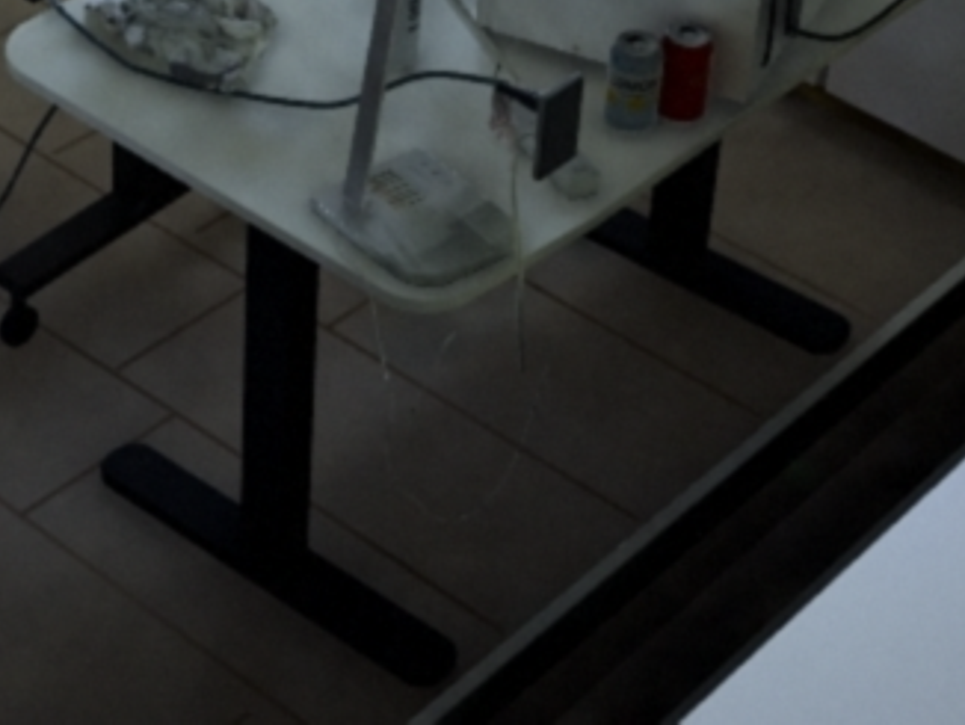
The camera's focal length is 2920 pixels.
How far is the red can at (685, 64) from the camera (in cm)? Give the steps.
Actual size ≈ 13.1 cm
Edge pixels: (683, 124), (688, 21)
Size in the image = √((688 − 683)² + (124 − 21)²) = 103 px
Depth = focal length × actual size ÷ size in the image = 2920 × 13.1 ÷ 103 = 371.4 cm
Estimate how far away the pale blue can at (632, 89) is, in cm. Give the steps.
Actual size ≈ 13.1 cm
Edge pixels: (627, 132), (640, 29)
Size in the image = √((640 − 627)² + (132 − 29)²) = 104 px
Depth = focal length × actual size ÷ size in the image = 2920 × 13.1 ÷ 104 = 367.8 cm
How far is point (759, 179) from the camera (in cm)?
486.2
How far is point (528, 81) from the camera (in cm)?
378.9
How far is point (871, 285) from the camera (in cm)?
462.5
